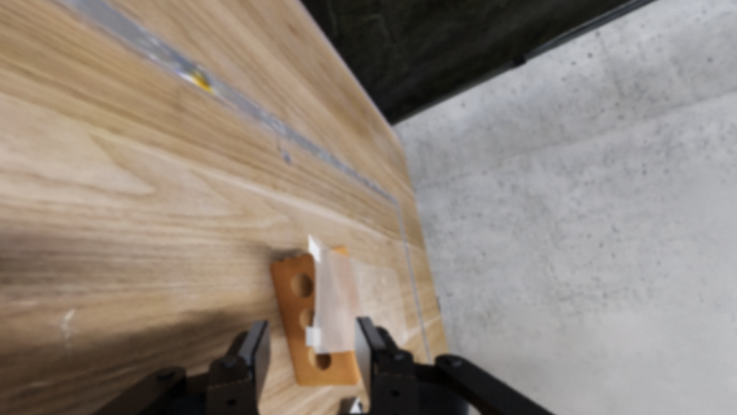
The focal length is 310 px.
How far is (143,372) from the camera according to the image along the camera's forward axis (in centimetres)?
13.2

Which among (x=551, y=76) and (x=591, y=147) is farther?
(x=551, y=76)

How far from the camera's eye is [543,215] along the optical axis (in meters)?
0.815

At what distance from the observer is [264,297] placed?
0.225 meters

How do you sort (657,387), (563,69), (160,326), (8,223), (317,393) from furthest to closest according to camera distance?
(563,69) > (657,387) > (317,393) > (160,326) > (8,223)

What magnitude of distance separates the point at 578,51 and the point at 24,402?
3.602 ft

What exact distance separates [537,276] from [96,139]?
865 mm

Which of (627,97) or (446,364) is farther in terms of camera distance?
(627,97)

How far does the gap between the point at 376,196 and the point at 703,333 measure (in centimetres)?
69.9

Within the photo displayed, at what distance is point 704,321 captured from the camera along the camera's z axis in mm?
683

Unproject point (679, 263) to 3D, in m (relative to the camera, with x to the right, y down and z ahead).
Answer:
(0.625, 0.121, 0.715)

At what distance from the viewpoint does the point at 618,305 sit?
28.78 inches

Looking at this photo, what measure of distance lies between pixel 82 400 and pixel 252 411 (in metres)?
0.102

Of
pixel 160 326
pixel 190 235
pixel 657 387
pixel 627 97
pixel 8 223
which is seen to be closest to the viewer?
pixel 8 223

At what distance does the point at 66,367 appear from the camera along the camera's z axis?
0.106 meters

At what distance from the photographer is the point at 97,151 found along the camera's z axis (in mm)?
141

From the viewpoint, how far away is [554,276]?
2.561ft

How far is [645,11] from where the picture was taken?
2.747ft

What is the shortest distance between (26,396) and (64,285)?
0.135 feet

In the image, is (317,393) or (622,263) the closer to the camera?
(317,393)

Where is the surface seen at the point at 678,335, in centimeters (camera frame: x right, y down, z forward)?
(60.9, 26.2, 69.1)

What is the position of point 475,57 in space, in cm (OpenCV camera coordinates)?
(23.4, -34.4, 77.8)

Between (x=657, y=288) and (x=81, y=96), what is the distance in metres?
0.961
